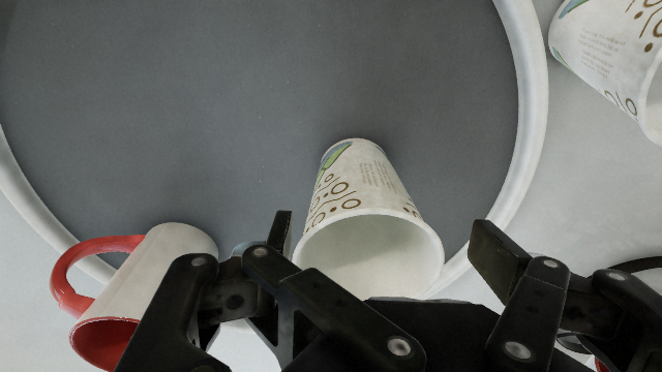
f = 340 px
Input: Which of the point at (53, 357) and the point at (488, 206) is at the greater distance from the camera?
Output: the point at (53, 357)
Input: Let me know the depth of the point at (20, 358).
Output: around 510 mm
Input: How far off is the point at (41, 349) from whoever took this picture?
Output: around 497 mm
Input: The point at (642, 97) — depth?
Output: around 163 mm
